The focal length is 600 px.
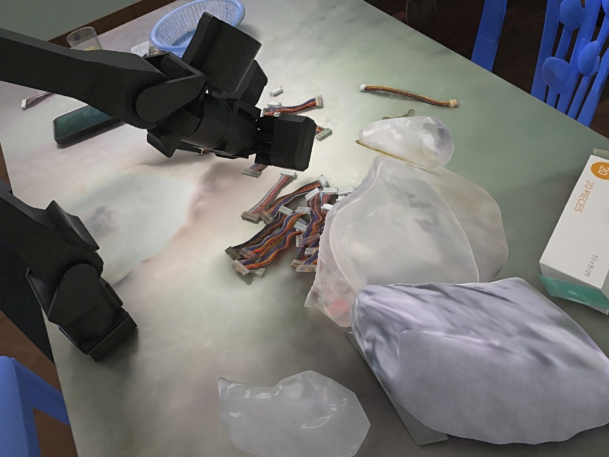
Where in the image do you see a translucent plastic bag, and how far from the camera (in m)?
[293, 429], 0.565 m

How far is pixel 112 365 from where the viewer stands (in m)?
0.679

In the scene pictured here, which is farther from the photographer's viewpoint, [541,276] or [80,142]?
[80,142]

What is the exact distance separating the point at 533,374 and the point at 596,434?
0.074 meters

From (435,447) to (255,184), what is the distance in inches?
17.39

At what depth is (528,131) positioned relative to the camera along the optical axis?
79.6 cm

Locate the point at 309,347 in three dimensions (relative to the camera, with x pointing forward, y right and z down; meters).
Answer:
(0.638, 0.005, 0.127)

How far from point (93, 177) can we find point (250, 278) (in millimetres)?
372

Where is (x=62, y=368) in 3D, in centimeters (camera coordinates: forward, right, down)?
(69.2, -28.2, 16.2)

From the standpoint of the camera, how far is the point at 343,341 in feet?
2.079

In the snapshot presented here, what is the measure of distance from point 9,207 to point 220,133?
0.220m

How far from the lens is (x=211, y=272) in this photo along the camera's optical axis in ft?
2.443

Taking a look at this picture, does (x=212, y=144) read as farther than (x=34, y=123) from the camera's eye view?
No

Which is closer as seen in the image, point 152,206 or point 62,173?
point 152,206

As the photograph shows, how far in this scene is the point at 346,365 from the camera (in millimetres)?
614

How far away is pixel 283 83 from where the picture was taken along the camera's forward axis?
1.007 meters

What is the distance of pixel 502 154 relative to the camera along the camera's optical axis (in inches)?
30.55

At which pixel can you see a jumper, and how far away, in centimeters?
(303, 190), 80.5 centimeters

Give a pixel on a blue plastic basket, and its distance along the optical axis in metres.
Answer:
[179, 49], 1.079 metres

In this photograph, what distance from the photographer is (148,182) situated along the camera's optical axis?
0.900m
